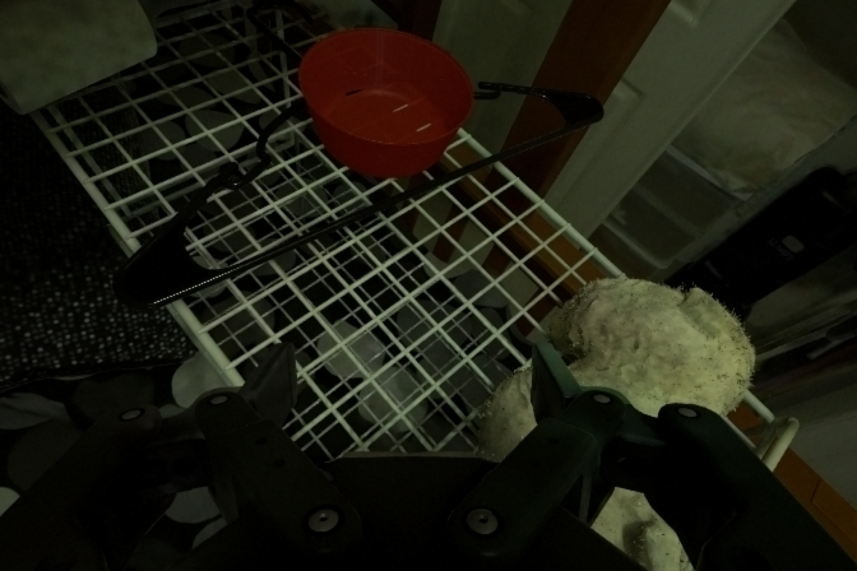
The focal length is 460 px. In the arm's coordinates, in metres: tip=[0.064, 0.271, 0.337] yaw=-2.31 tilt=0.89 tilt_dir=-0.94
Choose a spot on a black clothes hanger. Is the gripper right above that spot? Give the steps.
Black clothes hanger: pixel (171, 268)
Spot straight below the gripper: (331, 502)
Gap right in the image: about -0.126 m
Gap up in the image: about 0.082 m
Image right, in the arm's axes = (cos(yaw), sin(yaw)) = (cos(-2.31), sin(-2.31)) = (-0.674, -0.739)
Image up, in the arm's axes = (-sin(yaw), cos(yaw)) = (0.739, -0.674)
Move = gap right * image right + gap up * image up = -0.126 * (-0.674, -0.739) + 0.082 * (0.739, -0.674) = (0.146, 0.038) m
Goal = tip + move = (0.064, 0.271) + (0.146, 0.038) = (0.210, 0.309) m
Distance to move = sqrt(0.146^2 + 0.038^2) = 0.151 m
Lined up (within 0.02 m)? 0.151 >= 0.02, so no
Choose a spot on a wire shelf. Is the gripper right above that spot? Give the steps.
Wire shelf: pixel (546, 209)
Spot straight below the gripper: (331, 502)
Gap right in the image: about 0.119 m
Gap up in the image: about 0.167 m
Image right, in the arm's axes = (cos(yaw), sin(yaw)) = (cos(-2.31), sin(-2.31)) = (-0.674, -0.739)
Image up, in the arm's axes = (-sin(yaw), cos(yaw)) = (0.739, -0.674)
Move = gap right * image right + gap up * image up = 0.119 * (-0.674, -0.739) + 0.167 * (0.739, -0.674) = (0.043, -0.200) m
Goal = tip + move = (0.064, 0.271) + (0.043, -0.200) = (0.107, 0.071) m
Distance to move = sqrt(0.043^2 + (-0.200)^2) = 0.205 m
Lined up (within 0.02 m)? 0.205 >= 0.02, so no
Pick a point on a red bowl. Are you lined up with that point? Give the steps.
Red bowl: pixel (367, 134)
Spot straight below the gripper: (331, 502)
Gap right in the image: about -0.020 m (measured parallel to the ground, though from here the point appears right of the landing spot)
Gap up in the image: about 0.215 m
Image right, in the arm's axes = (cos(yaw), sin(yaw)) = (cos(-2.31), sin(-2.31)) = (-0.674, -0.739)
Image up, in the arm's axes = (-sin(yaw), cos(yaw)) = (0.739, -0.674)
Move = gap right * image right + gap up * image up = -0.020 * (-0.674, -0.739) + 0.215 * (0.739, -0.674) = (0.172, -0.130) m
Goal = tip + move = (0.064, 0.271) + (0.172, -0.130) = (0.236, 0.141) m
Distance to move = sqrt(0.172^2 + (-0.130)^2) = 0.216 m
Lined up (within 0.02 m)? 0.216 >= 0.02, so no
